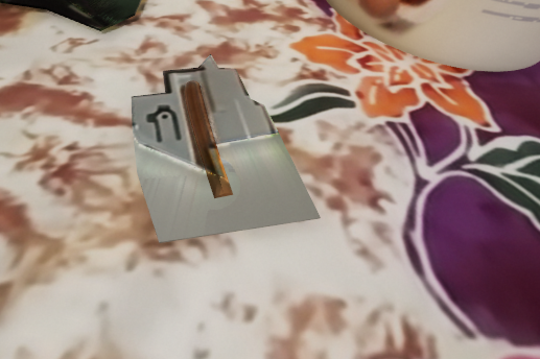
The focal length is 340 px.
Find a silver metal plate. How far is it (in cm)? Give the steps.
Location: (191, 176)
Opposite edges: (137, 176), (278, 132)
Size in pixels = sqrt((278 - 137)**2 + (176 - 132)**2) = 148 px
True size ~ 5.4 cm
Depth = focal length * true size / size in pixels = 340 * 5.4 / 148 = 12.4 cm
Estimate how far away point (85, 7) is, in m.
0.167
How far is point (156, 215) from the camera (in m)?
0.105
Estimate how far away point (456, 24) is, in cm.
16.7
